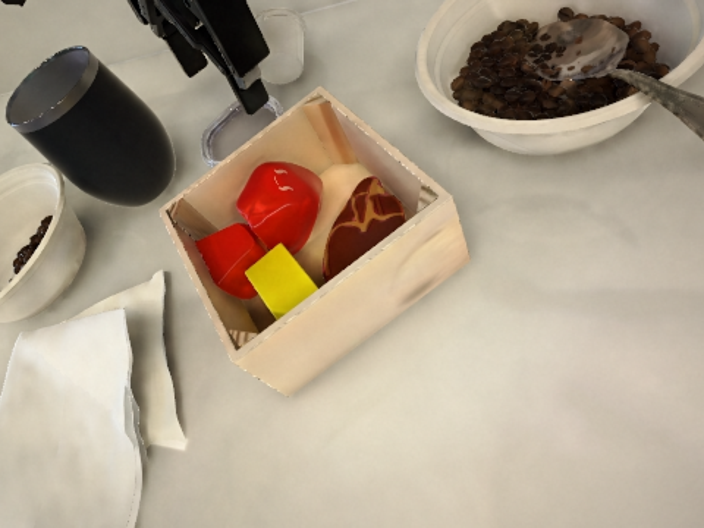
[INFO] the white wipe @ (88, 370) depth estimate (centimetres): 30.6
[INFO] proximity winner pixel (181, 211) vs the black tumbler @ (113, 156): pixel (181, 211)
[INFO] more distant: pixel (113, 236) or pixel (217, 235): pixel (113, 236)
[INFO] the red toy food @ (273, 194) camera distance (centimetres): 29.2
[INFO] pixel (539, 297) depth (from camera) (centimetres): 26.1
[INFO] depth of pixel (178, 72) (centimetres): 50.9
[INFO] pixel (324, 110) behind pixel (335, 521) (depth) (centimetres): 6.7
